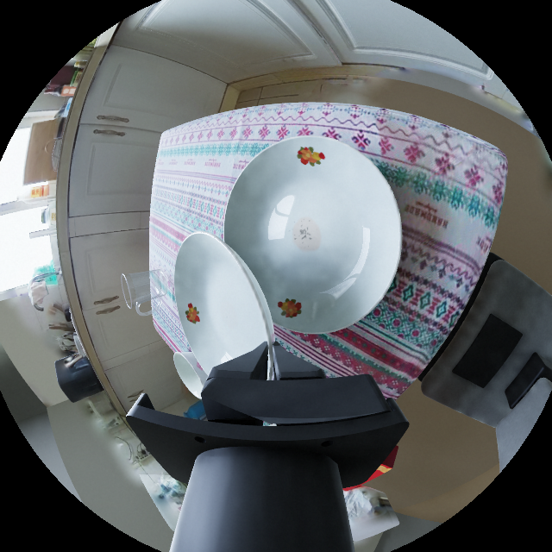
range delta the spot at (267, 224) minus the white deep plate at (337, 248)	41 millimetres
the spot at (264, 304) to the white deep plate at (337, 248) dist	86 millimetres
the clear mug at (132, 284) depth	352 millimetres
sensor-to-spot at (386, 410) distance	52 millimetres
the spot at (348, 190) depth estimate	159 millimetres
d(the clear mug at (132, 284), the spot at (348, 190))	416 millimetres
